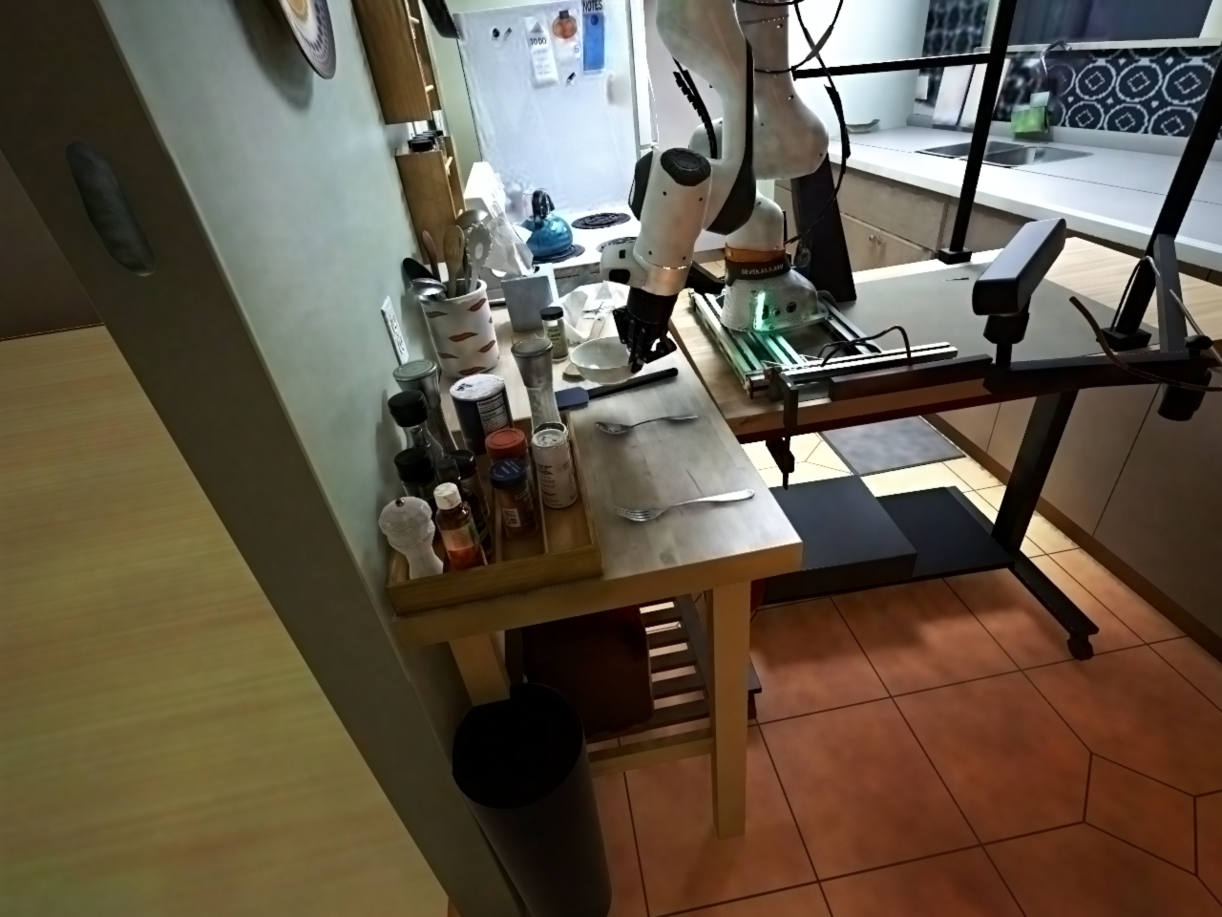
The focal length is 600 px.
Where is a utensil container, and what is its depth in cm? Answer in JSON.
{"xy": [469, 352], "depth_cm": 129.0}
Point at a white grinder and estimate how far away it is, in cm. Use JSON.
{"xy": [405, 521], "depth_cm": 69.4}
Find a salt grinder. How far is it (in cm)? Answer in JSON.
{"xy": [541, 398], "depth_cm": 95.0}
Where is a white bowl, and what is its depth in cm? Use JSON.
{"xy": [603, 357], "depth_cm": 114.1}
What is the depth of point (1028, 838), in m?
1.29
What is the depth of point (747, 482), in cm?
90.6
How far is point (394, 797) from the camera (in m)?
0.93
